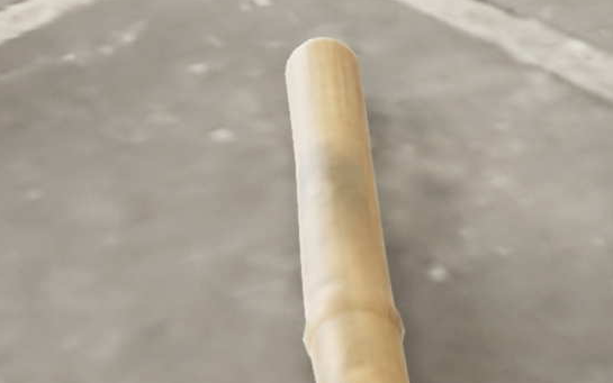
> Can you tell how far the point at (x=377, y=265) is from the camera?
About 43.5 centimeters.
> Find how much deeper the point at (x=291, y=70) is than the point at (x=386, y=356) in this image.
About 13.7 centimeters.
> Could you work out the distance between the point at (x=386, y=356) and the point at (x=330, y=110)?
About 12.6 centimeters.
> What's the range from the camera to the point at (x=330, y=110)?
About 49.9 centimeters.
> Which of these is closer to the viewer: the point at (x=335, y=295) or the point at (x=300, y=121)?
The point at (x=335, y=295).
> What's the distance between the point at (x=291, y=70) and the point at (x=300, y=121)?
About 3.7 centimeters.
